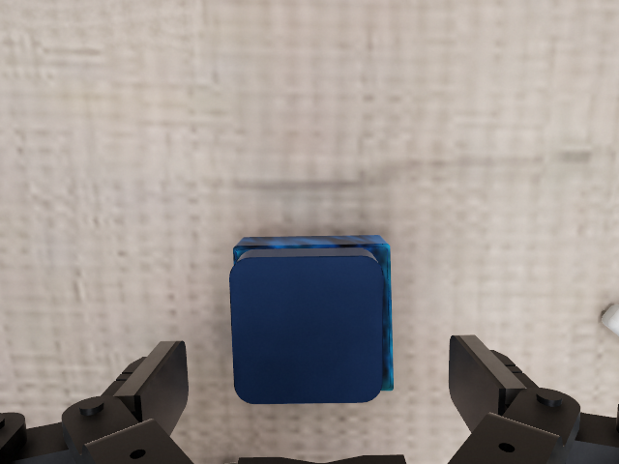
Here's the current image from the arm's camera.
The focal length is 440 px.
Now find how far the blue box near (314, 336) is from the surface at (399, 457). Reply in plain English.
Approximately 8.9 cm.
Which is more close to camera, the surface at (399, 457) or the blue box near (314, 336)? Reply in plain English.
The surface at (399, 457) is closer.
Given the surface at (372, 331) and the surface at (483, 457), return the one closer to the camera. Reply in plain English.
The surface at (483, 457) is nearer the lens.
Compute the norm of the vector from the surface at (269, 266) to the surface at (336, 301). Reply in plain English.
I'd say 2.9 cm.
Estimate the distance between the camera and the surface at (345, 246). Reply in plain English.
Estimated at 18.1 cm.
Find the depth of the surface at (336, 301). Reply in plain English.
The camera is 16.7 cm from the surface at (336, 301).
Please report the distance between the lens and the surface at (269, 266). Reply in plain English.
Somewhere near 16.5 cm.
